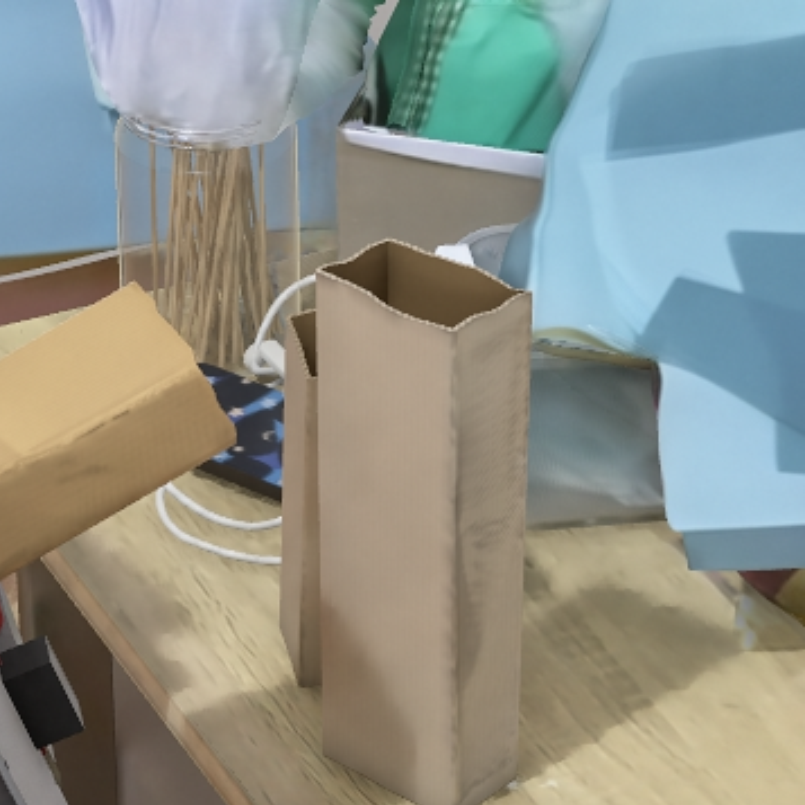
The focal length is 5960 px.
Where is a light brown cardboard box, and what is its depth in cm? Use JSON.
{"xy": [420, 639], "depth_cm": 289.4}
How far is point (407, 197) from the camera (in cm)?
324.9
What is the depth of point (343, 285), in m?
2.830
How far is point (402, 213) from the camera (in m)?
3.256
